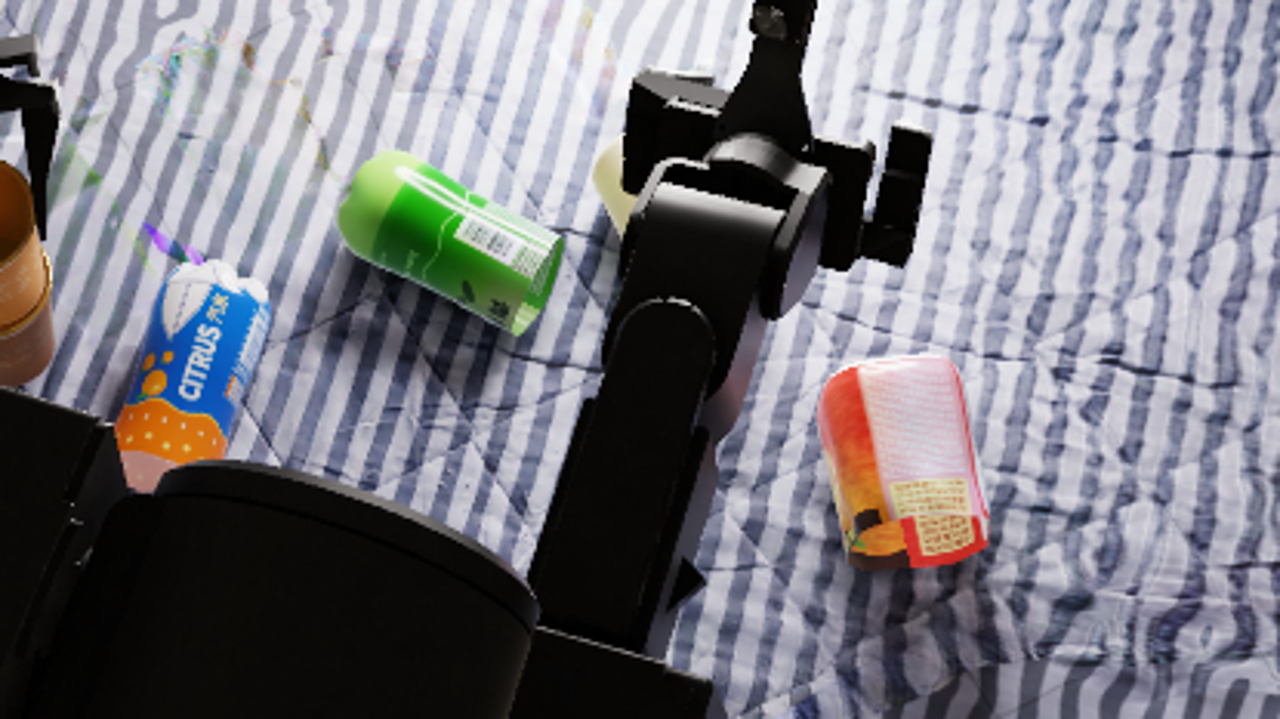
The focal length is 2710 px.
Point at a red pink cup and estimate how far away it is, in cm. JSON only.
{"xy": [908, 486], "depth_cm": 142.0}
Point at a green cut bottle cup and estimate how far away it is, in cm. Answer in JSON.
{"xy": [504, 254], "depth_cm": 150.9}
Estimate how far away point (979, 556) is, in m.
1.48
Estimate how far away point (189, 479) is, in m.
0.77
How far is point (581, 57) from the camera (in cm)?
164.0
